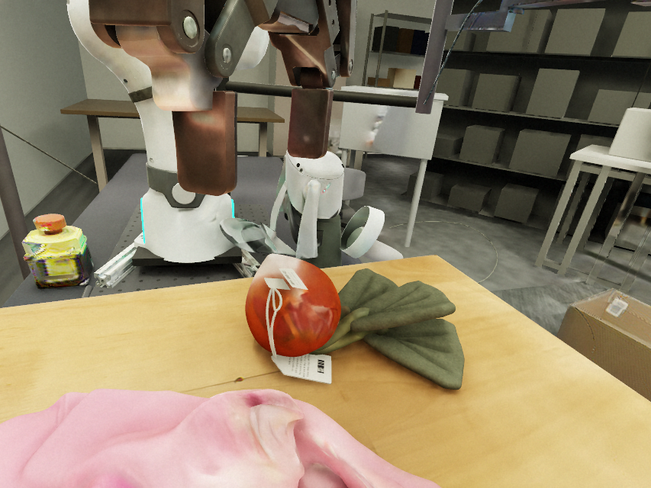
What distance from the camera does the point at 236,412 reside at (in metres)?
0.166

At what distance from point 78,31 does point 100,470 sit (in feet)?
1.674

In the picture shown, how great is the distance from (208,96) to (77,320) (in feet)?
0.941

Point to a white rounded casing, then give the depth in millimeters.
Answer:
(317,198), 530 millimeters

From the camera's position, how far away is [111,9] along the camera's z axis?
89 millimetres

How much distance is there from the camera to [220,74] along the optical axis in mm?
110

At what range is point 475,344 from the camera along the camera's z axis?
339 mm

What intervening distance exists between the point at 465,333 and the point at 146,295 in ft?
1.005

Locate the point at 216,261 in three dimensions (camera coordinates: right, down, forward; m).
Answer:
(-0.181, 0.030, 0.599)

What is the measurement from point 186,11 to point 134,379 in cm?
25.2

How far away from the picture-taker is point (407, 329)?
0.317m

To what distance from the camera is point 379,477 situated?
151 millimetres

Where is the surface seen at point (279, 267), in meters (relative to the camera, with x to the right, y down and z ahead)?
(-0.036, 0.018, 0.285)

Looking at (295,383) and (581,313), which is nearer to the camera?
(295,383)

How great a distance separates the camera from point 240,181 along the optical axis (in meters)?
1.213

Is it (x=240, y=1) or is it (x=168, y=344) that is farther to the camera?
(x=168, y=344)

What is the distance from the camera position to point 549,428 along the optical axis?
0.263 m

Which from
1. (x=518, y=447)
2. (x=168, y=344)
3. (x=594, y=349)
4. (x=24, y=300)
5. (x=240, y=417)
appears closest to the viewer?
(x=240, y=417)

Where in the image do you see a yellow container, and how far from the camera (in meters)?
(51, 266), 0.542 meters
